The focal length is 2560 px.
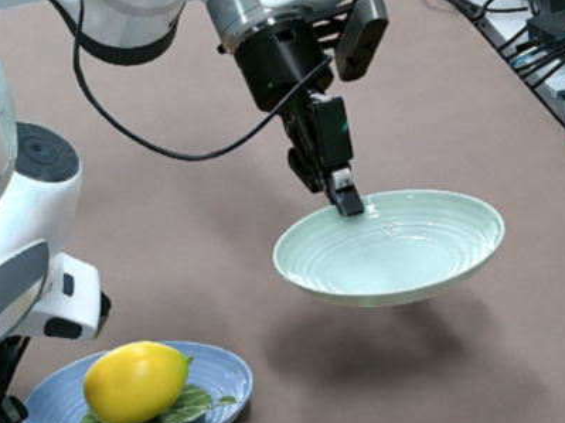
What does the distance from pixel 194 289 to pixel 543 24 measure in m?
0.67

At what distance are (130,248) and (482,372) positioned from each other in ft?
1.57

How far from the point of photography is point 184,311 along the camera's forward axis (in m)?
2.37

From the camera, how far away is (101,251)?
2.53 meters

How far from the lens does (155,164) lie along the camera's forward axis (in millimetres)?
2712

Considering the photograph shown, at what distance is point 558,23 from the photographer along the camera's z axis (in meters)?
2.88

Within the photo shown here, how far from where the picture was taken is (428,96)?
2778mm

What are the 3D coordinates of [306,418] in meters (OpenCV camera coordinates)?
(0.020, 0.174, 2.153)

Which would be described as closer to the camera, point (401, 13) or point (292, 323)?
point (292, 323)

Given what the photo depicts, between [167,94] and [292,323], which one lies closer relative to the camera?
[292,323]

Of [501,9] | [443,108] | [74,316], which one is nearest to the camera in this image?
[74,316]

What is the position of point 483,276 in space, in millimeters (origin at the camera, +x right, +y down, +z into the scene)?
(185, 60, 2352)

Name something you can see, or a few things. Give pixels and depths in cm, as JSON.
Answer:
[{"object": "green plate", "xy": [329, 248], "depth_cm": 222.3}, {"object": "yellow lemon", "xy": [111, 398], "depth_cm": 213.6}]

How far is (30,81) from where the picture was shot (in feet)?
9.85

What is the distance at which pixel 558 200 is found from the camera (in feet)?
8.14

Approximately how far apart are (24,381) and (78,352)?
6.2 centimetres

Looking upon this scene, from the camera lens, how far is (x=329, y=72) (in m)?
2.28

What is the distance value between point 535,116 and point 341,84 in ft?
0.86
